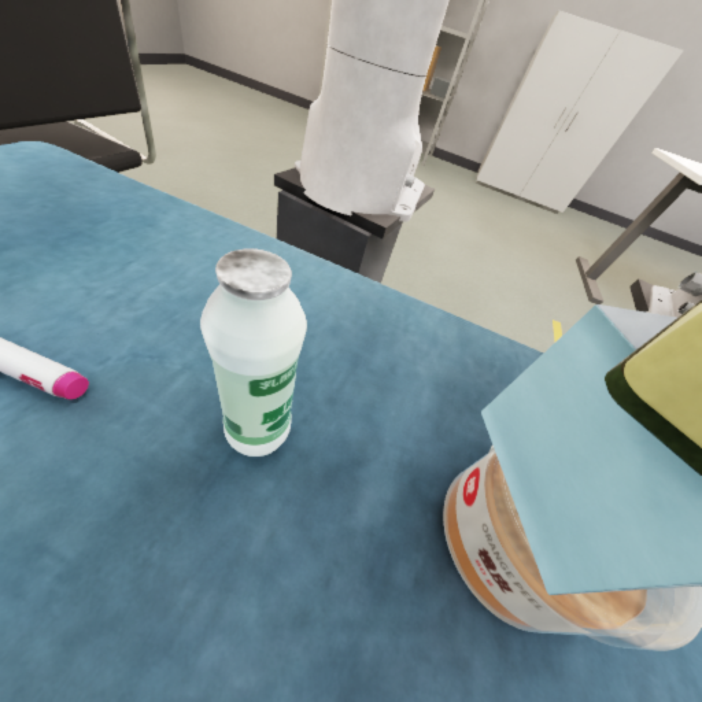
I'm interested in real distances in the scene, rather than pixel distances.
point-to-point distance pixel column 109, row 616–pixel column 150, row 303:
19 centimetres
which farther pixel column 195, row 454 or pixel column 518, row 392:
pixel column 195, row 454
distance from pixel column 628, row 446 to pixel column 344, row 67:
39 centimetres
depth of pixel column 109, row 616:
12 centimetres
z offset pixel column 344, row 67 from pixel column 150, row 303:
7 centimetres
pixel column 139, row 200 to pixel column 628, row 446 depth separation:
23 centimetres
